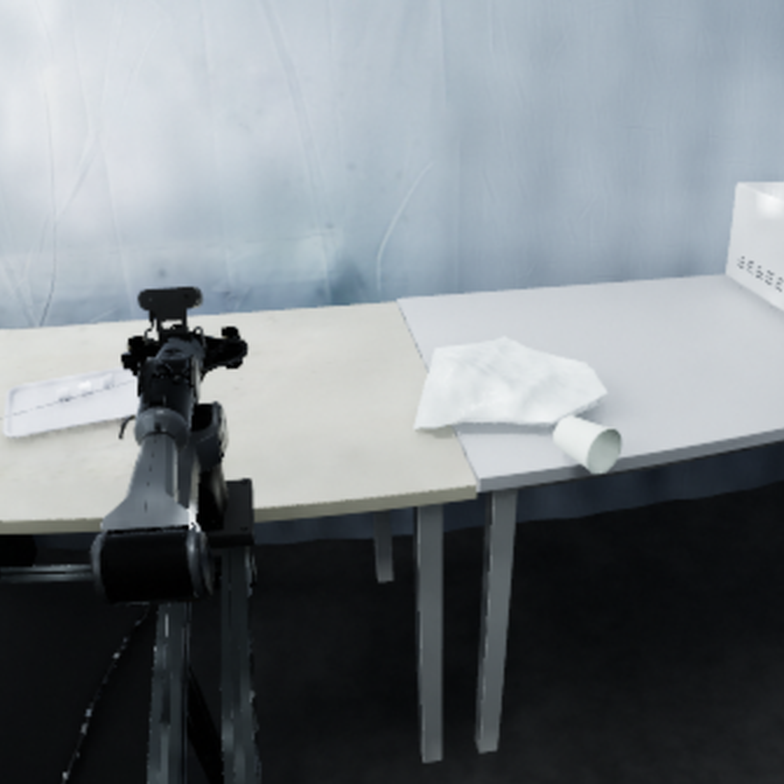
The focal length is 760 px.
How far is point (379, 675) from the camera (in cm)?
154.2
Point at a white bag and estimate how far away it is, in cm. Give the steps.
Location: (544, 393)
Edges: (425, 383), (599, 380)
Apparent size = √((599 - 425)² + (383 - 380)²) = 174 px
Real size ≈ 29.0 cm
Distance from the camera = focal length · real size / apparent size = 760 · 29.0 / 174 = 126.7 cm
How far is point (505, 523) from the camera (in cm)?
113.0
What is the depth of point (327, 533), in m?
1.985
